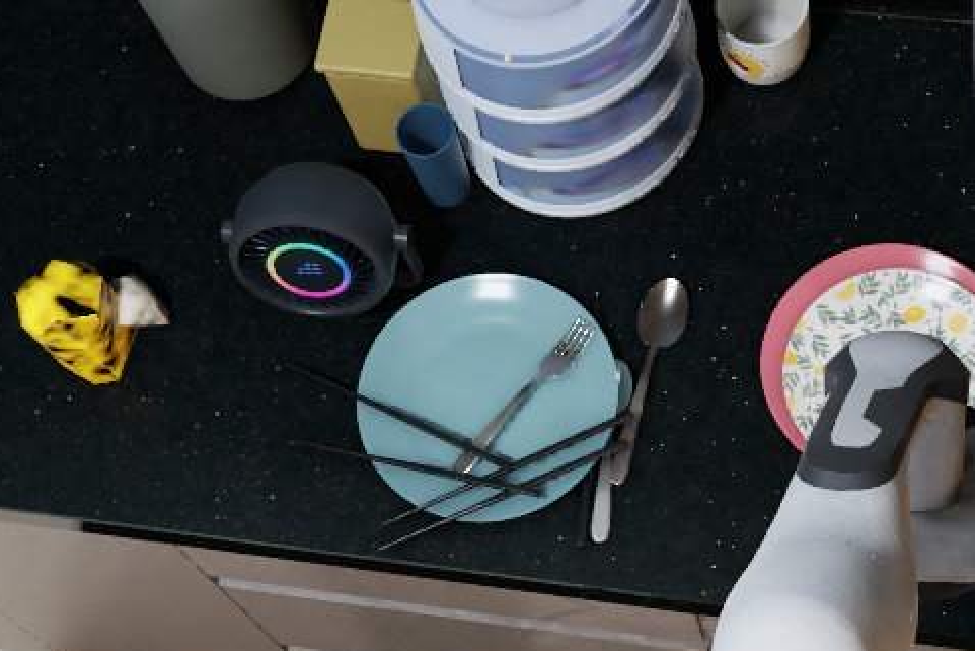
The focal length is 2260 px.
What's the table fan's width?
A: 0.5 feet
B: 0.3 feet
C: 1.7 feet
D: 0.9 feet
A
What's the depth to the blue cup near (416, 140)?
A: 10.0 feet
B: 3.1 feet
C: 6.7 feet
D: 4.5 feet
C
